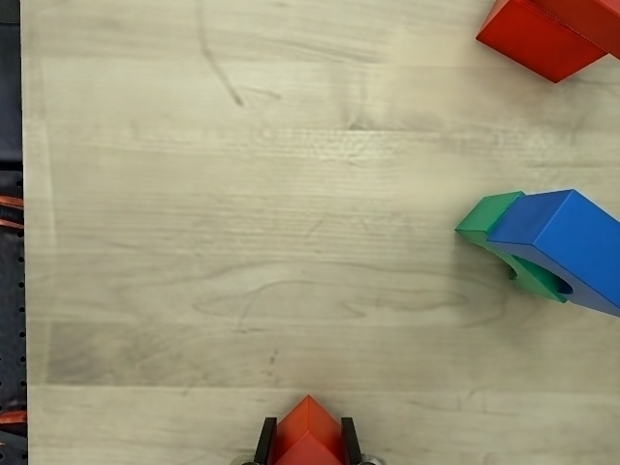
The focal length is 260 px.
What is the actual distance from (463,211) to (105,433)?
0.277 metres

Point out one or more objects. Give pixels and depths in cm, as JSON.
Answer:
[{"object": "blue block", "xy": [589, 273], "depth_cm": 10.7}, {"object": "red block", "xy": [558, 49], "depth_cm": 14.3}]

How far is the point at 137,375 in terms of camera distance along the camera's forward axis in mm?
168

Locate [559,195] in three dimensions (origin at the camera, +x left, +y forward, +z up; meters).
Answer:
(-0.107, 0.110, 0.016)

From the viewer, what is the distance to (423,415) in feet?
0.556

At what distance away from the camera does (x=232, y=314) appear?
167 mm

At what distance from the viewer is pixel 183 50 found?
162 millimetres

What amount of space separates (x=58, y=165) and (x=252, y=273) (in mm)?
142

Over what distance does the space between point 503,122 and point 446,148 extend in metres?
0.040

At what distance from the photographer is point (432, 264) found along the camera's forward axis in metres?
0.166

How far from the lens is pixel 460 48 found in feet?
0.531

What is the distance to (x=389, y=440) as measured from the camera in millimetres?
170

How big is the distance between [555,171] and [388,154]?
4.25 inches

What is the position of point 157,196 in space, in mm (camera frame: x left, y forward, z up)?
(98, 165, 23)

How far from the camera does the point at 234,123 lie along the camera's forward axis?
0.163 m
